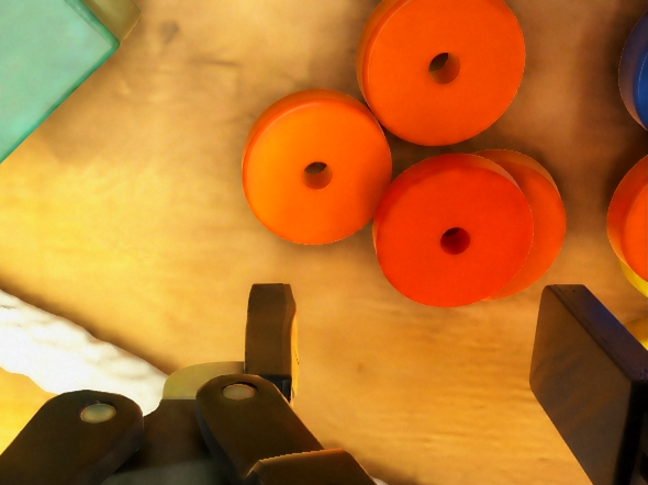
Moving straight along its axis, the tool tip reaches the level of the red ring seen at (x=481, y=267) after 0.050 meters.
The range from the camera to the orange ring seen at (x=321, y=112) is 0.212 meters.
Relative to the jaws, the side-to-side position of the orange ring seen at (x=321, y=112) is 0.013 meters left.
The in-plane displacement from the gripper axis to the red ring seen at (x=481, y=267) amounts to 0.026 meters right and 0.011 meters down.
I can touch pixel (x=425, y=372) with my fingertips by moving 0.020 meters right, 0.051 meters down and 0.070 meters forward.
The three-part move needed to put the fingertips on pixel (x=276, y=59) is 0.023 meters left, 0.034 meters up and 0.070 meters forward.
